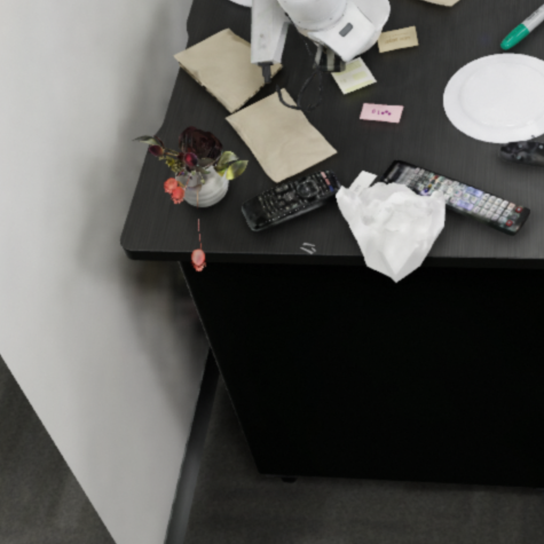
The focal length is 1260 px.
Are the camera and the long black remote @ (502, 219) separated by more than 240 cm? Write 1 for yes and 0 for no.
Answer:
0
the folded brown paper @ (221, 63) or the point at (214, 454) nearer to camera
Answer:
Closer: the folded brown paper @ (221, 63)
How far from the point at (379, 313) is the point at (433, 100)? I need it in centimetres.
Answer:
Best guess: 34 cm.
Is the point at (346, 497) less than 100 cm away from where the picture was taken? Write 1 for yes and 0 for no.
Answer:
0
